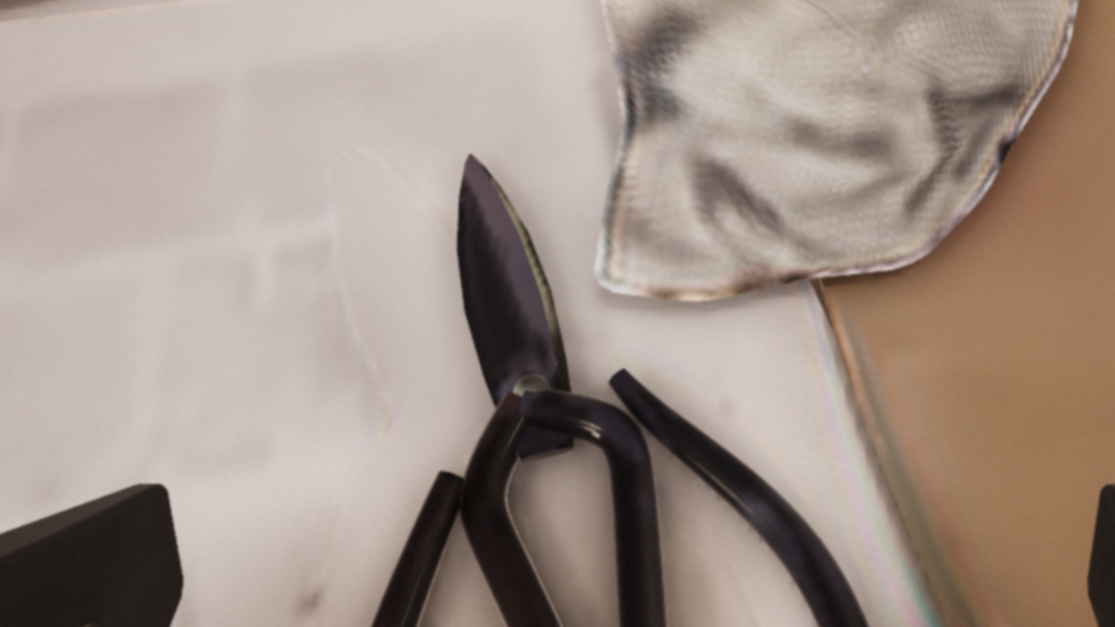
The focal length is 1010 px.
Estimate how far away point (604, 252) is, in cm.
20.1
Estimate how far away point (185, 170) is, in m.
0.241
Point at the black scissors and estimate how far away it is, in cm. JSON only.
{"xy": [506, 356], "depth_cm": 20.3}
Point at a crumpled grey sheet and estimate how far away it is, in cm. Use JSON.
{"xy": [784, 43], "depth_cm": 20.1}
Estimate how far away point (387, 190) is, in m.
0.236
